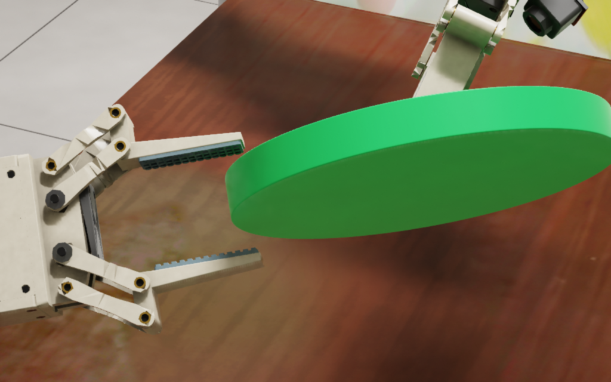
The photo places the green round plate @ [429, 150] at a depth of 0.800 m.
In the real scene, the green round plate @ [429, 150] and point [364, 344] are separated by 0.324 m, point to point.
The real-world distance between point [556, 55] and point [122, 212] is approximately 0.452 m.
Along the camera's viewing axis, point [265, 293] is 1.145 m out.
